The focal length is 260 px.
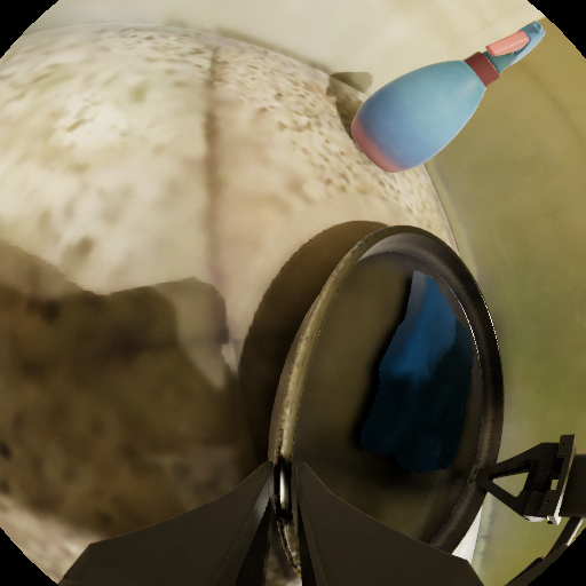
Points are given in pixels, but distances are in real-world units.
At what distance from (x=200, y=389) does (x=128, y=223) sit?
78 millimetres

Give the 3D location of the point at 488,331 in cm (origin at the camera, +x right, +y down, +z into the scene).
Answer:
(20.3, 4.0, 21.3)

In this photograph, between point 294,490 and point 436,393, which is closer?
point 294,490

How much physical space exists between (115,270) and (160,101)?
0.115m

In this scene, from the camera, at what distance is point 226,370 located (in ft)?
0.341

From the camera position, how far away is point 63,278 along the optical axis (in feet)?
0.247

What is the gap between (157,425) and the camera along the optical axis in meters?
0.083

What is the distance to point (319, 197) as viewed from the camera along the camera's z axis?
6.36 inches

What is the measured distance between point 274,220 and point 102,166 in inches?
3.83

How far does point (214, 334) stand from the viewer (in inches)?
4.15

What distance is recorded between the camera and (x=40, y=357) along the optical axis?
2.49 inches

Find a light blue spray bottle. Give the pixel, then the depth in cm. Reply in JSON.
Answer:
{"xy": [419, 113], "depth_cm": 15.3}

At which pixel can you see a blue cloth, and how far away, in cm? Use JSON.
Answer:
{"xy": [436, 366], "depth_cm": 16.0}

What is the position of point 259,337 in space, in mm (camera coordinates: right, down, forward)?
(-15, 20, 116)

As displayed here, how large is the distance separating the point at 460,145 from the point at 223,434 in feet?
1.264

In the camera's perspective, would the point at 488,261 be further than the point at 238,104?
Yes

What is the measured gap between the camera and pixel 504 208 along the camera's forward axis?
218 mm

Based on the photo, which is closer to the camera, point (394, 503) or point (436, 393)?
point (394, 503)

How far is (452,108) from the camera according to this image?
13.9 centimetres
